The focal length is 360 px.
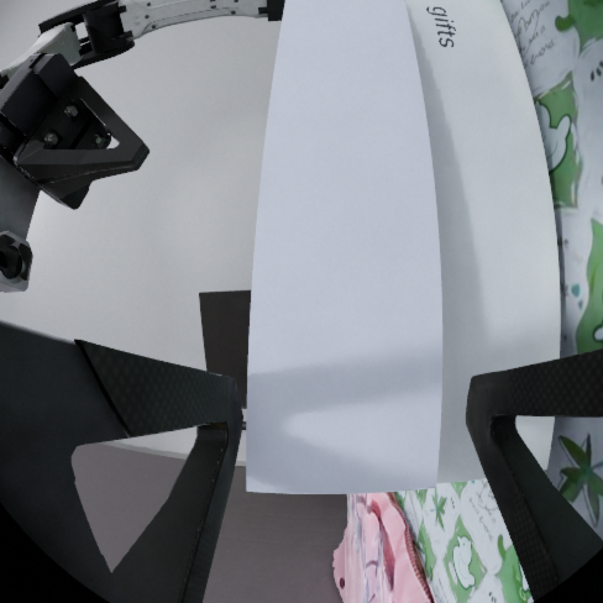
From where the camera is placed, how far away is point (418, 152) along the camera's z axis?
0.089m

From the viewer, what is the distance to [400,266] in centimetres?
8.4

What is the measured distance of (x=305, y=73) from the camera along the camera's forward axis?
93 mm

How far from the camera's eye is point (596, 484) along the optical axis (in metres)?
0.066

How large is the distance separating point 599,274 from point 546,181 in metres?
0.037

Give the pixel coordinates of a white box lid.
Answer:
(351, 148)

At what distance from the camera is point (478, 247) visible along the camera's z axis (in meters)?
0.094

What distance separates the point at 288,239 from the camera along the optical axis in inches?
3.36

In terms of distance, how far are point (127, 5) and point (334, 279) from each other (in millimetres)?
490

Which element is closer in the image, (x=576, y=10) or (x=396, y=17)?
(x=576, y=10)

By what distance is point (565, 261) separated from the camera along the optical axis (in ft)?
0.300

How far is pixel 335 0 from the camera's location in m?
0.099

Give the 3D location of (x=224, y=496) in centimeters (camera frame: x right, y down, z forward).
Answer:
(-1.6, 4.0, 6.6)

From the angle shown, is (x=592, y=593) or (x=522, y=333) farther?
(x=522, y=333)

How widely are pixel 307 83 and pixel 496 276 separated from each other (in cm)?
8.0

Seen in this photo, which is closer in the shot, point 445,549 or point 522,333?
point 522,333

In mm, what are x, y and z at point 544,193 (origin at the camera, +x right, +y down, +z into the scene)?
(77, -34, 92)
